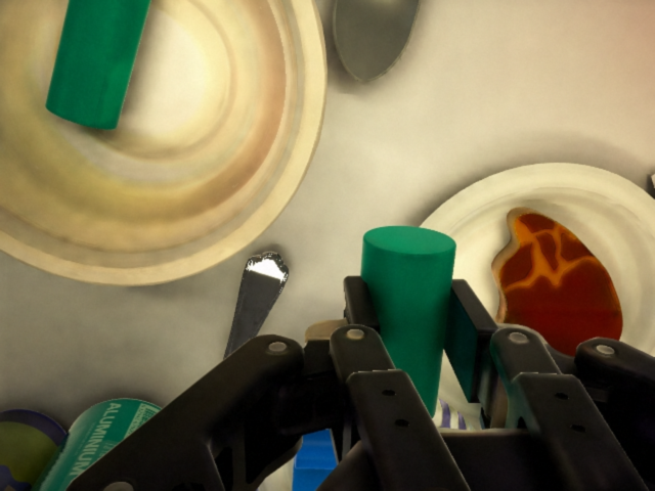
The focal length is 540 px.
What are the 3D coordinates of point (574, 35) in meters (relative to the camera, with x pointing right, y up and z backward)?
(0.111, 0.094, -0.241)

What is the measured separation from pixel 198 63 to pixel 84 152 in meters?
0.065

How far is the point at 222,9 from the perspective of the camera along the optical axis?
226 mm

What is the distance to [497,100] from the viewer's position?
24.9 cm

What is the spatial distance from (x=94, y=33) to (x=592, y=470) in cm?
21.1

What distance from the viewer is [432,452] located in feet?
0.271

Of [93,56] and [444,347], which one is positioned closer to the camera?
[444,347]

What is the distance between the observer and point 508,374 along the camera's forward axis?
4.49 inches

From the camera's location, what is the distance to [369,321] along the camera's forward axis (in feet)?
0.454

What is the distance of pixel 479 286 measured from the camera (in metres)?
0.277

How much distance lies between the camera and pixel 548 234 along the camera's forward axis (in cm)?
25.5

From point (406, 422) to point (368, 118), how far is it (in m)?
0.183

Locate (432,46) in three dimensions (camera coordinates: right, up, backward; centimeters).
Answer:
(4.7, 8.9, -24.1)

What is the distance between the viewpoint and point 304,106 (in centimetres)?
18.9

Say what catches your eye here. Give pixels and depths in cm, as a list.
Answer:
- green cylinder [100, 71]: 21.0 cm
- metal fork [257, 282]: 27.2 cm

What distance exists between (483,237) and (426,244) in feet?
0.390

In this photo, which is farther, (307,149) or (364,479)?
(307,149)
